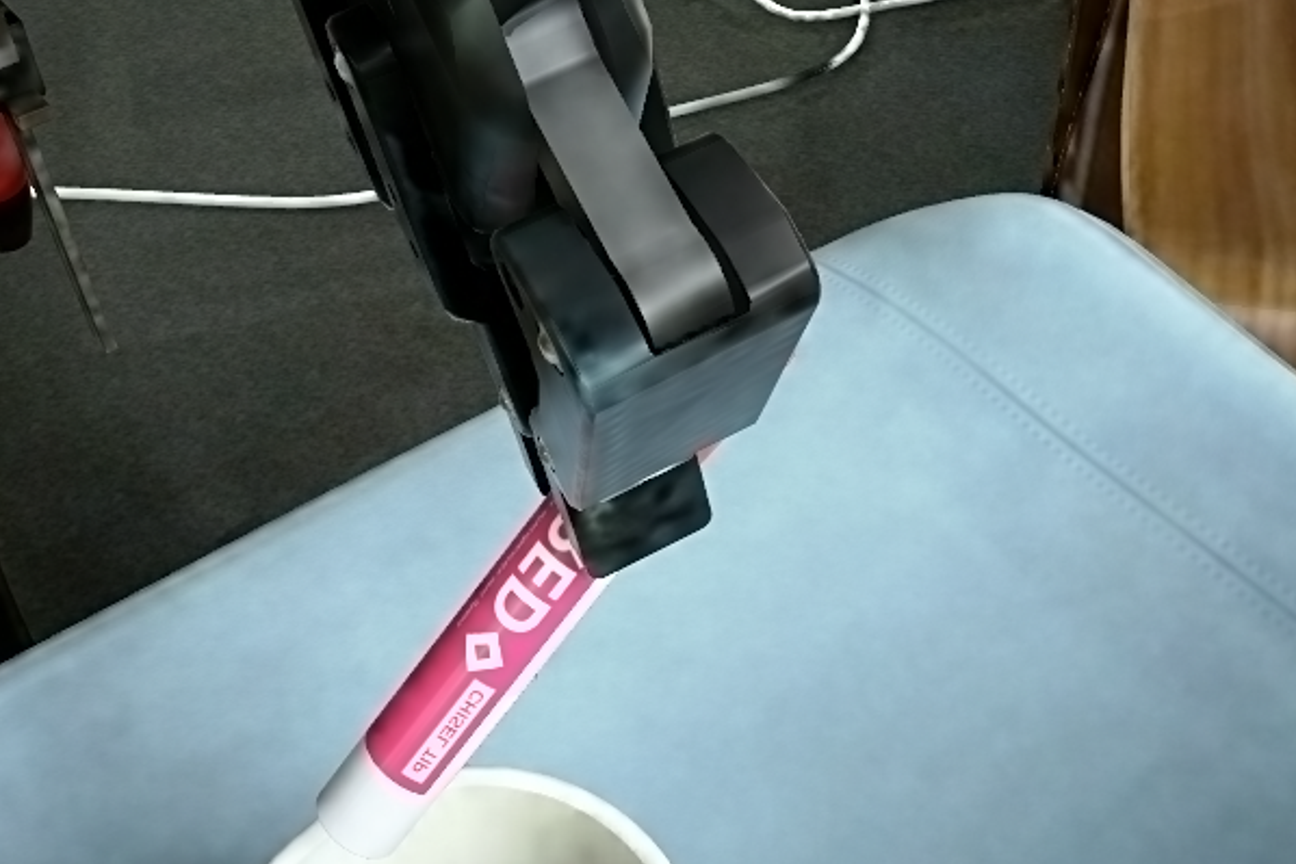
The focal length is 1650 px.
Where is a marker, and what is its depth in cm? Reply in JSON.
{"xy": [512, 603], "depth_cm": 26.7}
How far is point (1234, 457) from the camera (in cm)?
48.5
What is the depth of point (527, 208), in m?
0.189
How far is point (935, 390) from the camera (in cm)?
52.8
